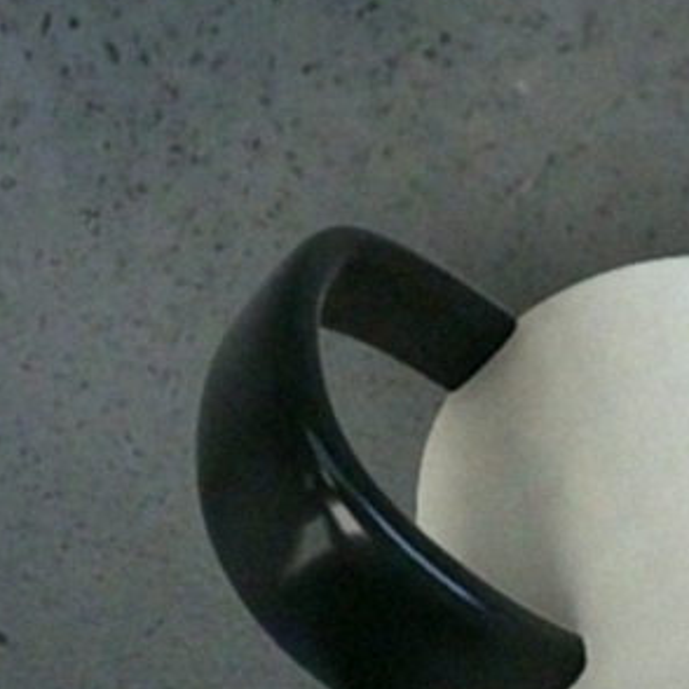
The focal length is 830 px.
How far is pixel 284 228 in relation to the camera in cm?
16.0

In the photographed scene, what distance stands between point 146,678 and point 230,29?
16.5 cm

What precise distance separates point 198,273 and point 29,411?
51 millimetres

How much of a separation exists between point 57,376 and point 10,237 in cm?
3.1

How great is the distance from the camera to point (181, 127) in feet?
0.498

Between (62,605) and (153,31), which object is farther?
(62,605)

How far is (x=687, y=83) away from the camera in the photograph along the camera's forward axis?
0.139 meters

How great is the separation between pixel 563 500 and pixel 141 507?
0.132 m

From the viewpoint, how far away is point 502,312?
0.394 feet

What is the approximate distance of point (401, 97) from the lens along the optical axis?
14.5 cm

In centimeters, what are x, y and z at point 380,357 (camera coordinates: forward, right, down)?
(17.2, 0.8, 0.3)

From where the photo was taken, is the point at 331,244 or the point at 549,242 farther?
the point at 549,242

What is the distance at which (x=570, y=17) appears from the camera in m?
0.136

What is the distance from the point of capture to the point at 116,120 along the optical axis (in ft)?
0.500

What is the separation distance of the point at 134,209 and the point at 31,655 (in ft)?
0.414

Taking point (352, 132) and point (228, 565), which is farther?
point (352, 132)

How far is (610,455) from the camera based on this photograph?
0.086 m

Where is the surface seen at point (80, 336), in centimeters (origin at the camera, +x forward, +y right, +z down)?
(17.5, -5.3, -0.2)

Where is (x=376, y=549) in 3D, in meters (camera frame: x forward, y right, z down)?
(0.064, 0.003, 0.016)

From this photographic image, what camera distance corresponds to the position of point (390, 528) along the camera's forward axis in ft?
0.212

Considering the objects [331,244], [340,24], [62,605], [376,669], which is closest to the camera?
[376,669]

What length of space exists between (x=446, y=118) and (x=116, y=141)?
61mm

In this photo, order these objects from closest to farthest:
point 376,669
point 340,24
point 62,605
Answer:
1. point 376,669
2. point 340,24
3. point 62,605
